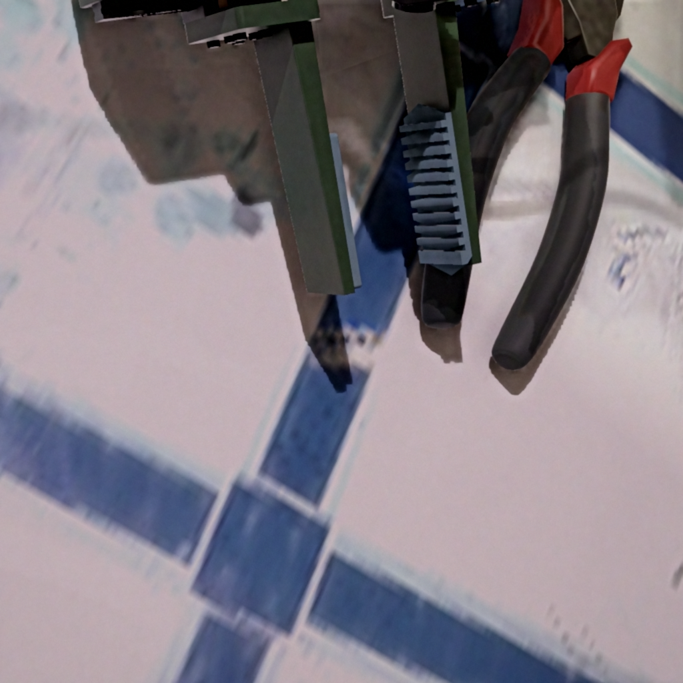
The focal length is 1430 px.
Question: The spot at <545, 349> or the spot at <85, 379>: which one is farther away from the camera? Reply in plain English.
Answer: Looking at the spot at <545, 349> and the spot at <85, 379>, the one further back is the spot at <545, 349>.

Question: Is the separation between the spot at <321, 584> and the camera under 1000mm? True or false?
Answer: true

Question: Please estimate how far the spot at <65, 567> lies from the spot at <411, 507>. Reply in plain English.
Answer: From the spot at <65, 567> to the spot at <411, 507> it is 119mm.

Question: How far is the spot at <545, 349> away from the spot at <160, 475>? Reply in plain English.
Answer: The spot at <160, 475> lies at a distance from the spot at <545, 349> of about 152mm.

